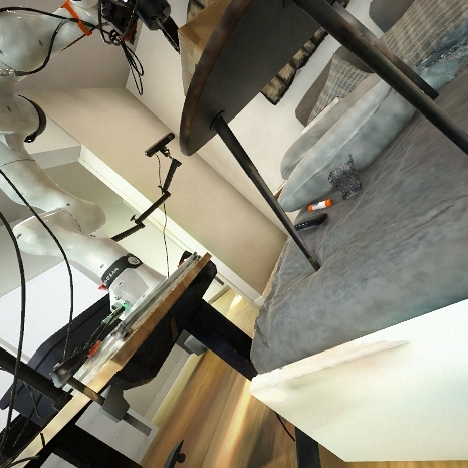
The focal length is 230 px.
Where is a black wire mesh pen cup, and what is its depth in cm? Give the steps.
Pixel: (354, 192)
Edges: (335, 187), (357, 174)
Size in pixels = √((357 − 335)² + (187 − 174)²) = 26 px
True size ≈ 9.2 cm
Distance = focal length × true size / size in pixels = 230 × 9.2 / 26 = 81.4 cm
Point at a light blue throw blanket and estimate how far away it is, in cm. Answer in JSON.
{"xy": [441, 67], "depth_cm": 83.2}
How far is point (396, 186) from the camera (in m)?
0.608
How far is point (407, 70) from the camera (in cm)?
75.1
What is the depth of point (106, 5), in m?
0.465
